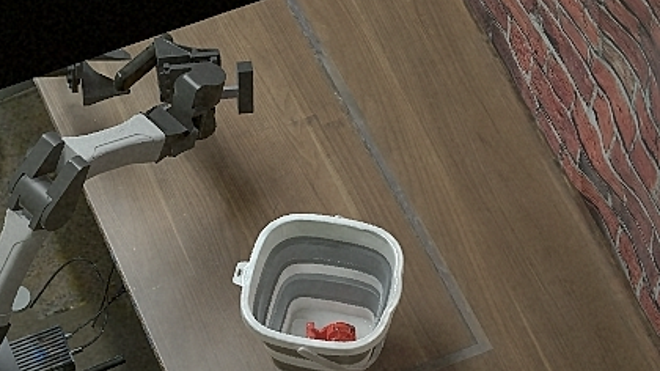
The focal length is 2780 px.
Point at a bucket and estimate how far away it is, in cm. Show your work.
Pixel: (324, 279)
Endpoints: (235, 271), (391, 323)
Apparent span = sqrt((391 - 235)^2 + (323 - 271)^2) = 164 px
Actual span: about 26.4 cm
Depth = focal length * actual span / apparent span = 2780 * 26.4 / 164 = 447.5 cm
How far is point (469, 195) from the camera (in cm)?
460.5
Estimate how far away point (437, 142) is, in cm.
466.8
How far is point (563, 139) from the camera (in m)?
4.559
